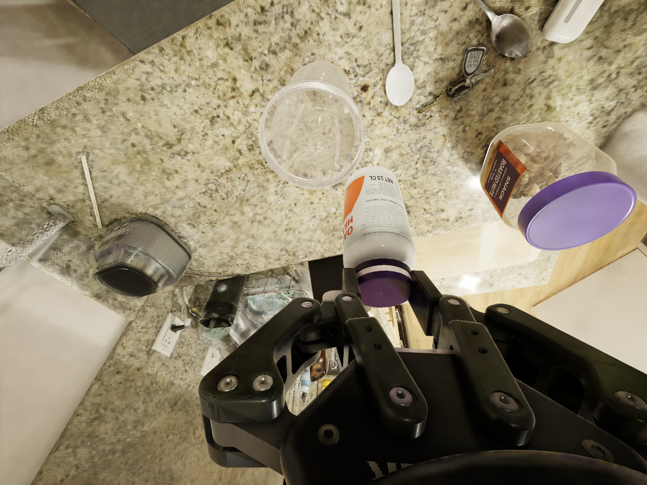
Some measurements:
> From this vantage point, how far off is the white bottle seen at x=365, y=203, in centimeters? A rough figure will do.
19
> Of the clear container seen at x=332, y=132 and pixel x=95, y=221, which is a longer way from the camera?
pixel x=95, y=221
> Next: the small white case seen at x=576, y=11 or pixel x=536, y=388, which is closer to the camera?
pixel x=536, y=388
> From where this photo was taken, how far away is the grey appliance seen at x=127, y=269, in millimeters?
542
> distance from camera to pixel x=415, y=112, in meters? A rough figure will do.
0.41
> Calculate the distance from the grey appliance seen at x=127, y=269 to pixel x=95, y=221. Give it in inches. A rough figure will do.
7
